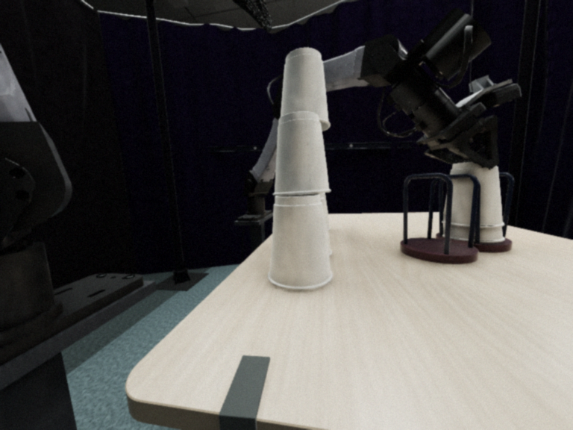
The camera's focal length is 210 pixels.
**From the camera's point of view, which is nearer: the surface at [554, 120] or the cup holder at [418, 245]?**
cup holder at [418, 245]

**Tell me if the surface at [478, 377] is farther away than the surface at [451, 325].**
no

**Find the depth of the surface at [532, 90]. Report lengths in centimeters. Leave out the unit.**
135.4

